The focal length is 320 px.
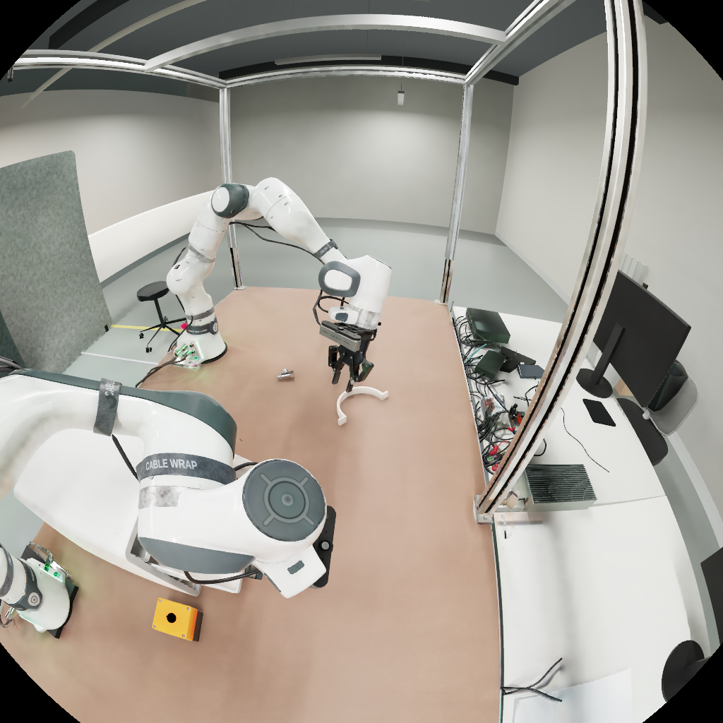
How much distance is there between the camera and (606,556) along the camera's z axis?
0.539m

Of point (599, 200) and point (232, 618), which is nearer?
point (599, 200)

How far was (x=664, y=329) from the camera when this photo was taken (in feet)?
2.358

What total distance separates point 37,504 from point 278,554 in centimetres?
51.6

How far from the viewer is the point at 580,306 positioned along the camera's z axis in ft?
1.147

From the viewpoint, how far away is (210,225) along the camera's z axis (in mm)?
831

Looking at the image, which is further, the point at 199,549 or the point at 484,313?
the point at 484,313

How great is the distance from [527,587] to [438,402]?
0.630 meters

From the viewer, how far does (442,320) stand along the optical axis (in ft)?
4.806

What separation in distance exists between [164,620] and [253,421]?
0.617 meters

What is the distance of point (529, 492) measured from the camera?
27.27 inches

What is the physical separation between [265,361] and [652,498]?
146.9 centimetres

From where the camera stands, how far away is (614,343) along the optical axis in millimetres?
985

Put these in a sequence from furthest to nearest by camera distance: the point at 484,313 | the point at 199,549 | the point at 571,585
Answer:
1. the point at 484,313
2. the point at 571,585
3. the point at 199,549

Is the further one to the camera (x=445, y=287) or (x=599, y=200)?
(x=445, y=287)

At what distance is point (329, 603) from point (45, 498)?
22.89 inches

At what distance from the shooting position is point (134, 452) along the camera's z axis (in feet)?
1.405

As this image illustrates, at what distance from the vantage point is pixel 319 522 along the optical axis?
0.230 metres

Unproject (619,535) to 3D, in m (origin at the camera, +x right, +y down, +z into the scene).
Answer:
(0.725, 0.489, 0.578)

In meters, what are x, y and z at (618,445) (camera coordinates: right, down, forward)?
(0.927, 0.304, 0.843)

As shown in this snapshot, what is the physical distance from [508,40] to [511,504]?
48.74 inches

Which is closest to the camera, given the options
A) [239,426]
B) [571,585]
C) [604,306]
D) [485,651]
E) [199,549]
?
[199,549]

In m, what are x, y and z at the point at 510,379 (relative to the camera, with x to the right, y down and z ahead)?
(0.579, 0.070, 1.136)
